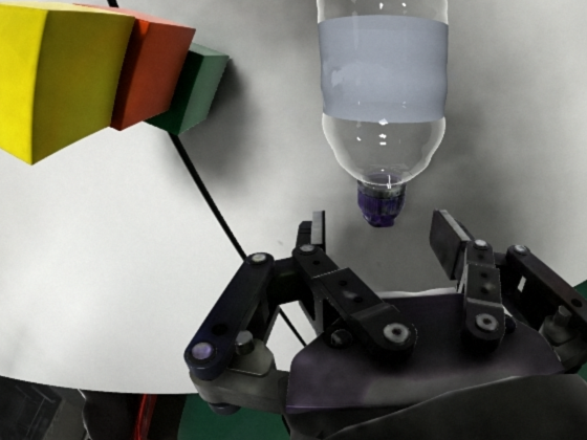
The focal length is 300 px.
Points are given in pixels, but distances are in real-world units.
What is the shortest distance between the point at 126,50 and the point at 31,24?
5.1 cm

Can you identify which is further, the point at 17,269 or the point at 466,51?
the point at 17,269

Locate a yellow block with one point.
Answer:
[53,51]

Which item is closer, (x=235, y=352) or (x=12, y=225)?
(x=235, y=352)

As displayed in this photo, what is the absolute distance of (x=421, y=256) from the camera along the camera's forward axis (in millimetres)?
258

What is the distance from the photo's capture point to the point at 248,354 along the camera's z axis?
8.1 cm

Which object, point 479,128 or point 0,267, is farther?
point 0,267

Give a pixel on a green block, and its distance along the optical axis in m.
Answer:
(197,87), 0.160 m

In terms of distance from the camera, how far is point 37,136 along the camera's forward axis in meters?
0.071

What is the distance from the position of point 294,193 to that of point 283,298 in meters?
0.129

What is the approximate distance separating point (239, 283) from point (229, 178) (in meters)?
0.148

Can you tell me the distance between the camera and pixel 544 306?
89 millimetres

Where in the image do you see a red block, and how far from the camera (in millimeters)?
[164,49], 117 millimeters

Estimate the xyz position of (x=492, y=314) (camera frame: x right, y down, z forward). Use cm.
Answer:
(5.4, 2.7, 6.8)

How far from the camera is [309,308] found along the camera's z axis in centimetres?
11.9

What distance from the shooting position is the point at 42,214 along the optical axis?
27.4cm

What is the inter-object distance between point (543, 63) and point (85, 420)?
1352 millimetres

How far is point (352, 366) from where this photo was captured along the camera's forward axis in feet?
0.223

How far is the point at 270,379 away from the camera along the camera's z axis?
7.5 centimetres

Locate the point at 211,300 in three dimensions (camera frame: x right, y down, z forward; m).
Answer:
(-0.087, 0.084, 0.306)
